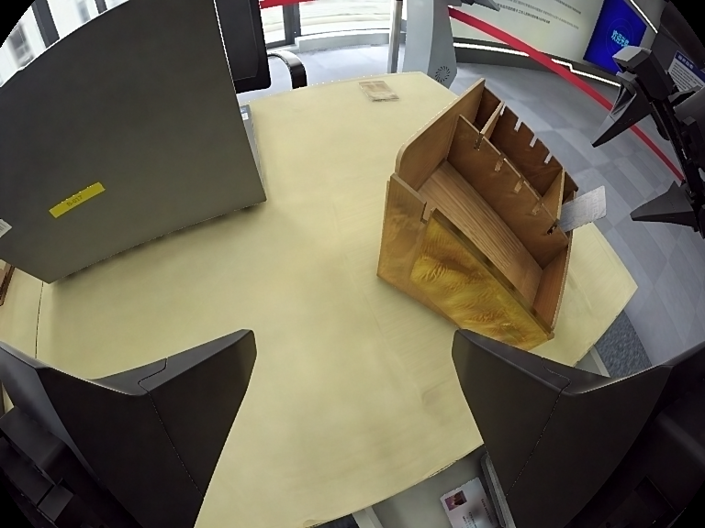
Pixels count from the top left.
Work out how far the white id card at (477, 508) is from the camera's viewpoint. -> 9.1 in.
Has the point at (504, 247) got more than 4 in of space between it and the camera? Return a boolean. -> True
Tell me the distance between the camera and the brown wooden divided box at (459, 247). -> 6.4 in.
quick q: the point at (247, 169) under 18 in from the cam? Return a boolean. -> True
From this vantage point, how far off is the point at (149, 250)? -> 10.9 in.
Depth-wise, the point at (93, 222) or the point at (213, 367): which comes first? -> The point at (213, 367).
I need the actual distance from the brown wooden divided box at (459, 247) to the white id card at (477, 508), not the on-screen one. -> 12.8 in.
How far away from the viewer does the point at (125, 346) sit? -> 8.5 in.
